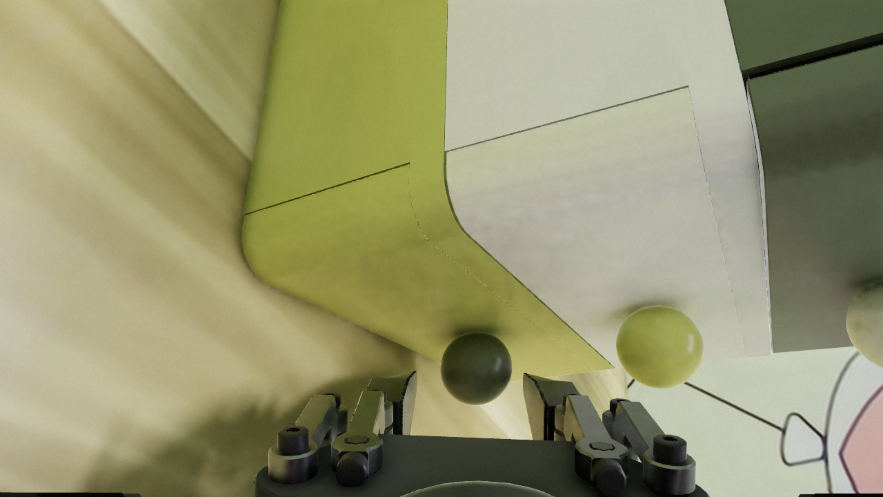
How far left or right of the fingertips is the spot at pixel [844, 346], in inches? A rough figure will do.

It's 6 inches to the right.

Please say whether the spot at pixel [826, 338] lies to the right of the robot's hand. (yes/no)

yes

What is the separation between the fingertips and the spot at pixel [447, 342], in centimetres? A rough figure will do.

Close to 2 centimetres.

